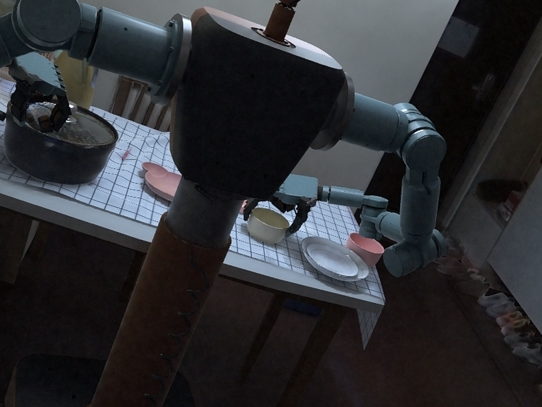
Along the viewing direction, how far away is the black pot @ 41,155?
5 ft
farther from camera: the spot at pixel 361,185 or the large white plate @ 304,242?
the spot at pixel 361,185
Between the black pot @ 41,155 and the beige bowl @ 267,228, what's the distance?
2 ft
